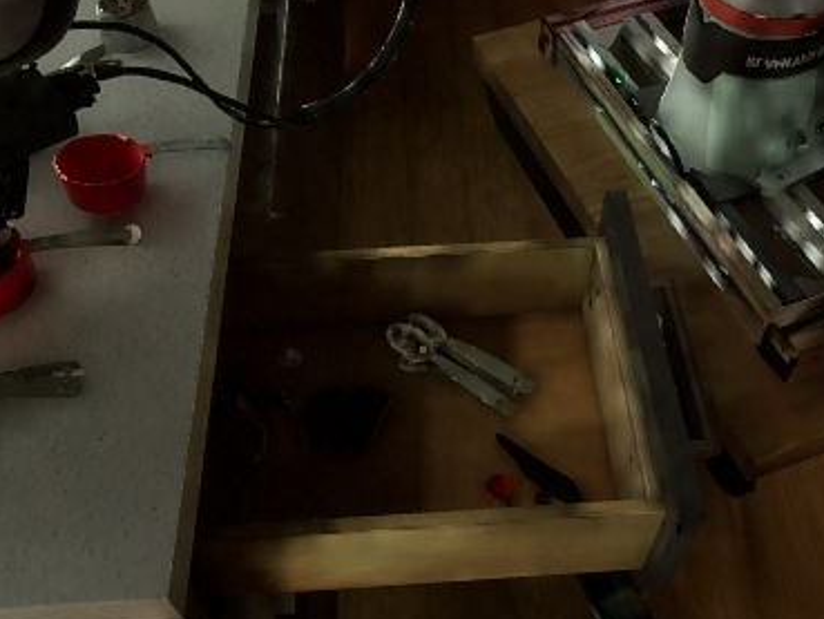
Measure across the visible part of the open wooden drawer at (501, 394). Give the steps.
True size ≈ 40.9 cm
Endpoints: (232, 394), (705, 394)
Size in pixels = 705 - 232 = 473 px
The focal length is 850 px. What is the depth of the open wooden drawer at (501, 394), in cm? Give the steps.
Depth = focal length * true size / size in pixels = 850 * 40.9 / 473 = 73.5 cm
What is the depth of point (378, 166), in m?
2.04
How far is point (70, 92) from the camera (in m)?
0.47
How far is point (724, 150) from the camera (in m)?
0.78
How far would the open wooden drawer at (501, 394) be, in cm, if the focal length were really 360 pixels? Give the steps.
Depth = focal length * true size / size in pixels = 360 * 40.9 / 473 = 31.1 cm
